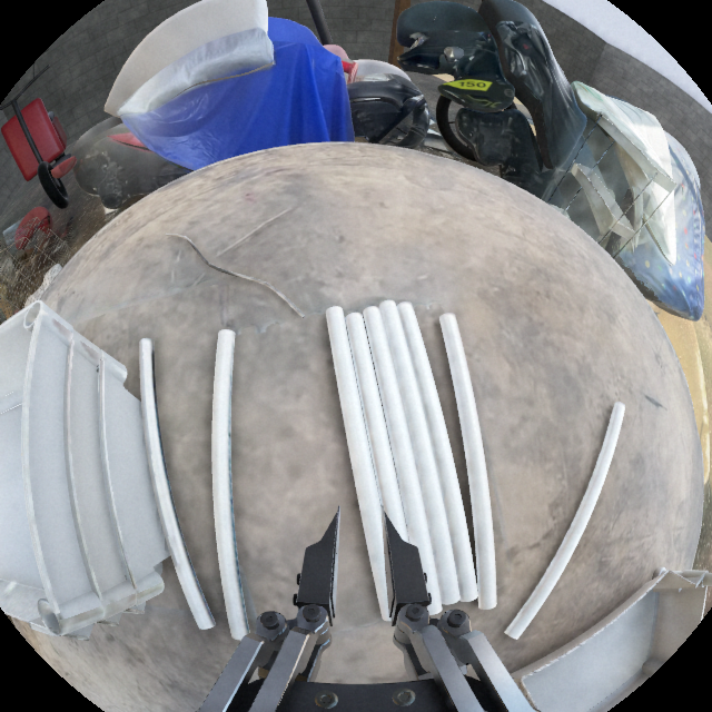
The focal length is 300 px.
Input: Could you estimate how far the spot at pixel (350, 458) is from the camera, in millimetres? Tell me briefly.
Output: Along the camera's viewing axis, the spot at pixel (350, 458) is 198mm out.
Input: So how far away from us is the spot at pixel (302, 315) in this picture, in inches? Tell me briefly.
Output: Relative to the camera, the spot at pixel (302, 315) sits at a depth of 9.7in.
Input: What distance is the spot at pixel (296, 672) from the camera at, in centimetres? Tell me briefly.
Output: The spot at pixel (296, 672) appears at a camera distance of 4.6cm.
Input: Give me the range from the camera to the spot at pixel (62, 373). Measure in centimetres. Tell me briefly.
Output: The distance from the camera to the spot at pixel (62, 373) is 11.3cm.
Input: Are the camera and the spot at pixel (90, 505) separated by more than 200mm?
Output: no
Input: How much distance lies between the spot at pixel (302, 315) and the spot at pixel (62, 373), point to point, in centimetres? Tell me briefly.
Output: Going straight from the spot at pixel (302, 315) to the spot at pixel (62, 373) covers 18.6cm.
